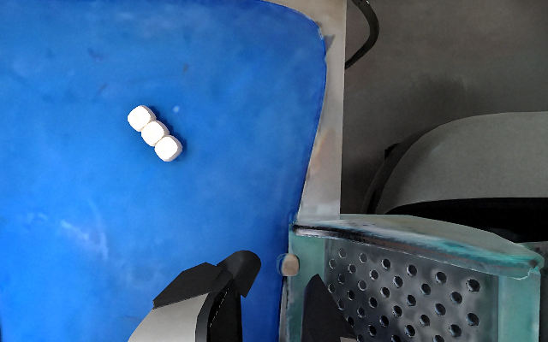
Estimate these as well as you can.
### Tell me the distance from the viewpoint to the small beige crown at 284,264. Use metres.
Approx. 0.158 metres.

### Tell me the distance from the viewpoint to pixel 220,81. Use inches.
Approx. 6.5 inches.

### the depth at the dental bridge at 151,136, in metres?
Approx. 0.157 metres.

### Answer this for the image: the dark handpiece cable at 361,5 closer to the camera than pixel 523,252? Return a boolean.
False

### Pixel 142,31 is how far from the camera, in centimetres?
Approx. 16.4 centimetres.

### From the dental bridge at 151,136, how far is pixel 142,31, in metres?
Approx. 0.046 metres.

